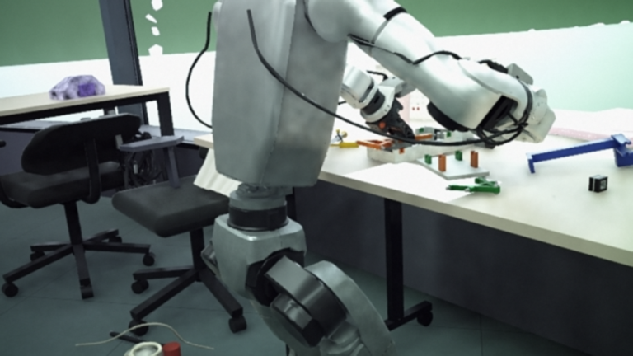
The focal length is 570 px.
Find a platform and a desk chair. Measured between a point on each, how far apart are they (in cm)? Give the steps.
Platform: at (446, 166), depth ≈ 94.6 cm
Desk chair: at (66, 149), depth ≈ 219.8 cm
Gap across the image ≈ 118.6 cm
Depth gap = 219.8 − 94.6 = 125.2 cm
Distance = √(gap across the image² + depth gap²) = √(118.6² + 125.2²) = 172.5 cm
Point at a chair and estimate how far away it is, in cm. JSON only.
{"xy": [199, 206], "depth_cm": 192.5}
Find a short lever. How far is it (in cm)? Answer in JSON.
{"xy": [484, 185], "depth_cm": 82.6}
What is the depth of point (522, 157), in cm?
100.5
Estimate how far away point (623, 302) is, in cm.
161.4
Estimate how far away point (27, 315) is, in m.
2.197
